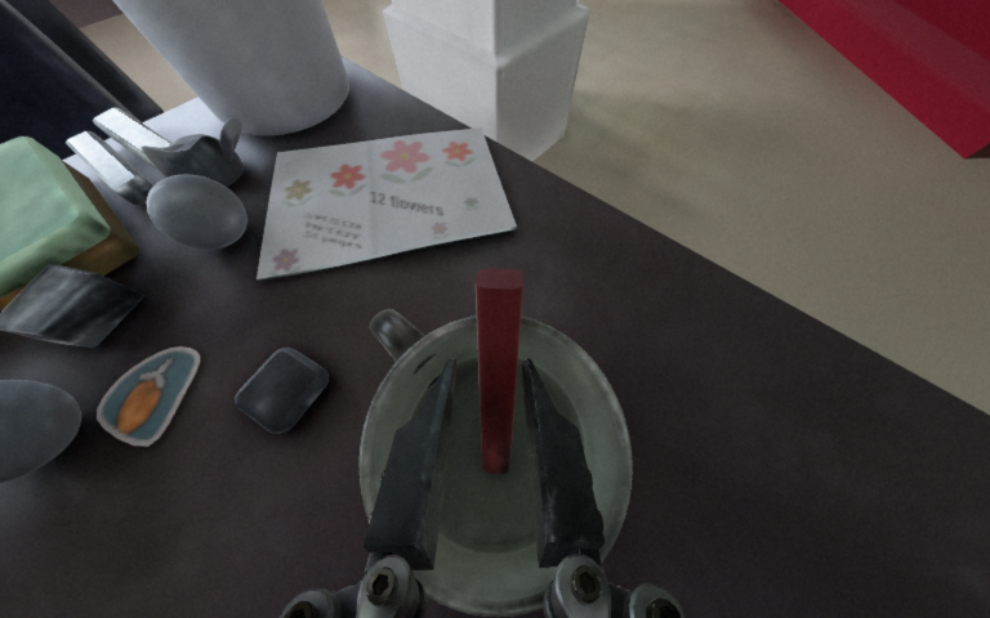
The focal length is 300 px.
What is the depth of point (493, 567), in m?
0.119
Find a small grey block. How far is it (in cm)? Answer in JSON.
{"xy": [71, 318], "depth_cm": 19.9}
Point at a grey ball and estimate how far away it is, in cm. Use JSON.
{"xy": [209, 215], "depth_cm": 21.8}
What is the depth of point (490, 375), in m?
0.122
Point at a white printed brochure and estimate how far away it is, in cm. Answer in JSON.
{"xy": [312, 216], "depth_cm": 26.2}
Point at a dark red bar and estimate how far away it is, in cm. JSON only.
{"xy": [490, 337], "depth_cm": 11.1}
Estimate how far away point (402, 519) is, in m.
0.066
